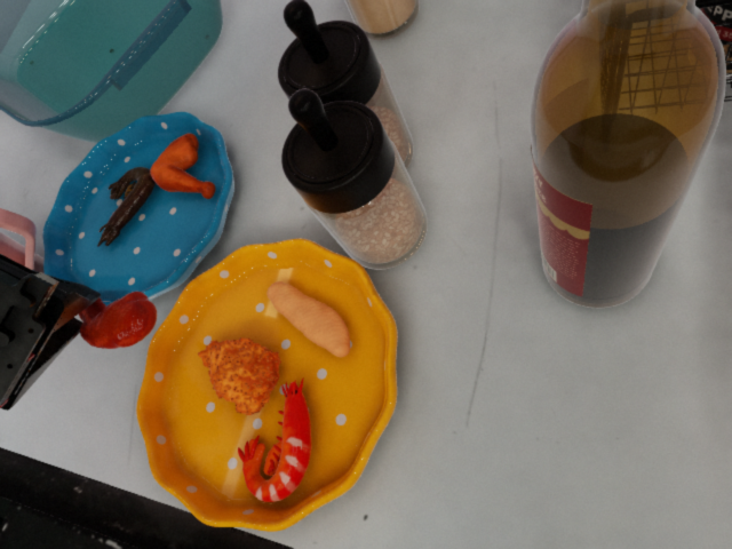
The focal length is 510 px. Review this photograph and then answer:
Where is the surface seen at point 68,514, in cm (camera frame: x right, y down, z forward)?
(-22.1, 17.8, 37.7)

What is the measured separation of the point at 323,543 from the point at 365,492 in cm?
3.9

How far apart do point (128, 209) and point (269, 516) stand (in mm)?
292

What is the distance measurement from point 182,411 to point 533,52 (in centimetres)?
37.8

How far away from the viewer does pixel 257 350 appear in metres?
0.342

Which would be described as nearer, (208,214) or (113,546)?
(113,546)

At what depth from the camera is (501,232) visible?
1.137 feet

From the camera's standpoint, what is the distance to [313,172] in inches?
11.04

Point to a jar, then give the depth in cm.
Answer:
[388, 239], 32.6 cm

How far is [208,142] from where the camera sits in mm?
460

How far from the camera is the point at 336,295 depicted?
0.360 m

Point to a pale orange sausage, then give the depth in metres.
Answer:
(300, 310), 0.351 metres

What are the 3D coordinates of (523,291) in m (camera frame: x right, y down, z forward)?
(0.101, 0.011, 0.326)

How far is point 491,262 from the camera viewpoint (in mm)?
341

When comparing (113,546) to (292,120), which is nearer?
(113,546)

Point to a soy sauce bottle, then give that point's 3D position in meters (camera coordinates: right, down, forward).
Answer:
(593, 157), at (0.078, -0.040, 0.175)

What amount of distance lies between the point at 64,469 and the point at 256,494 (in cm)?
20.6

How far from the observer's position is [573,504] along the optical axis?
0.273 meters

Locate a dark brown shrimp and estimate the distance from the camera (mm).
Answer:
[113,225], 449 mm

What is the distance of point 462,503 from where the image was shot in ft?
0.954

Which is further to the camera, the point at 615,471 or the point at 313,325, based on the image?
the point at 313,325
